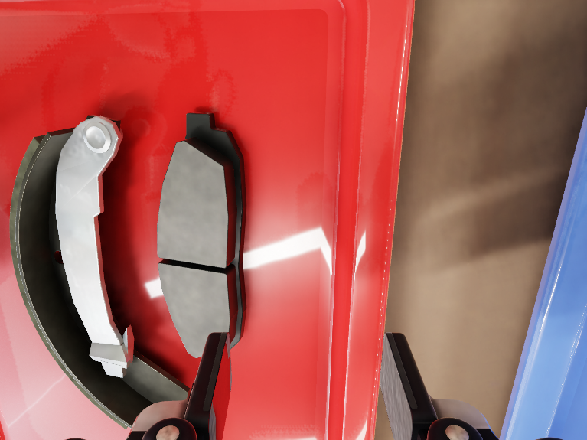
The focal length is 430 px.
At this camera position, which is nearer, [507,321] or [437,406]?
[437,406]

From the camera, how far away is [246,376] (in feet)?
0.706

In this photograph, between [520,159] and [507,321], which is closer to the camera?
[520,159]

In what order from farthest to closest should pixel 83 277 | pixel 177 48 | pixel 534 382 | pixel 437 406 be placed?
1. pixel 83 277
2. pixel 177 48
3. pixel 534 382
4. pixel 437 406

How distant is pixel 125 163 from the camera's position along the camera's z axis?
192 mm

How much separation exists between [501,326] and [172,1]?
0.601 ft

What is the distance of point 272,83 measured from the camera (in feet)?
0.539

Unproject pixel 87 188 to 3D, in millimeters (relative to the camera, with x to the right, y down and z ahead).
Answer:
(-86, -13, 178)

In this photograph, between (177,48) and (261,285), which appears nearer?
(177,48)

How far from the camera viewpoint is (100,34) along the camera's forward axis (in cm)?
17.5

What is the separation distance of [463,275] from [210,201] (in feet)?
0.347

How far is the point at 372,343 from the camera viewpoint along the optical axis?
156 mm

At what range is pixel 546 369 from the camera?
0.141m

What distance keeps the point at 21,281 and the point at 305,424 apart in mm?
150

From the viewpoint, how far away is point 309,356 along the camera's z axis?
0.201m

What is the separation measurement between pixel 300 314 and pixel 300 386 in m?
0.040

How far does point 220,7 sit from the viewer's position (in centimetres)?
16.0

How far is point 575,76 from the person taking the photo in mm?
141

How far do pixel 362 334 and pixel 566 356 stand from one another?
65 mm

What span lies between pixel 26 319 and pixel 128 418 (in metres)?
0.090

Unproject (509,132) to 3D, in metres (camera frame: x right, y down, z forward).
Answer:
(0.076, -0.031, 0.152)

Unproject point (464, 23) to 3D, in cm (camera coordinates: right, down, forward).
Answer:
(5.7, -6.6, 14.4)

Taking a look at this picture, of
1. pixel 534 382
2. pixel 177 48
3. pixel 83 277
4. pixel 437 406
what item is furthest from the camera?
pixel 83 277
